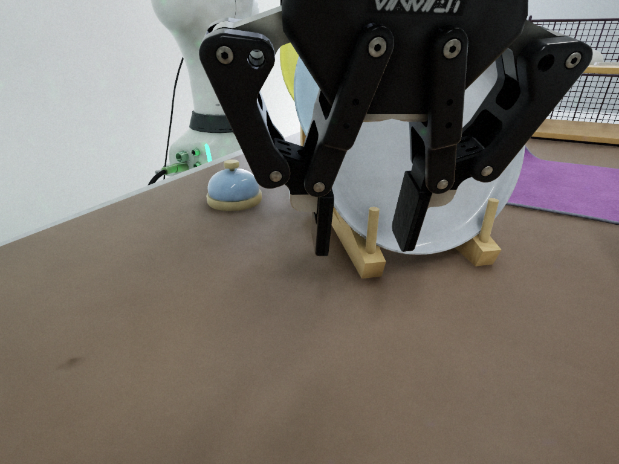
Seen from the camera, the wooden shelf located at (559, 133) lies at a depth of 29 inches.
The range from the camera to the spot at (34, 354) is 9 inches.
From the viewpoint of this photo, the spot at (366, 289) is 11 inches away.
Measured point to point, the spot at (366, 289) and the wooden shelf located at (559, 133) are 27 inches apart.
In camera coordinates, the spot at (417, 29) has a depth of 5 inches.
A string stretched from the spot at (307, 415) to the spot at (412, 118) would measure 6 inches.
